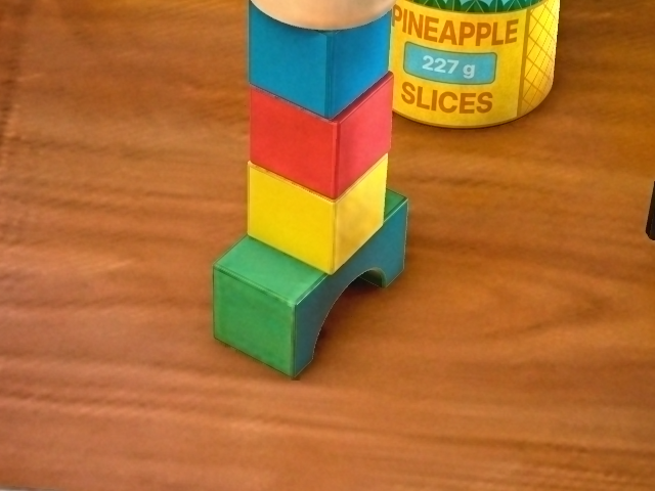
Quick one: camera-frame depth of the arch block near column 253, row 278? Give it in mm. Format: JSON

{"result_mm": 593}

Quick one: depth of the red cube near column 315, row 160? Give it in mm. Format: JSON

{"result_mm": 570}

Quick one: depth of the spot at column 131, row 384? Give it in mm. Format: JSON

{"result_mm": 603}

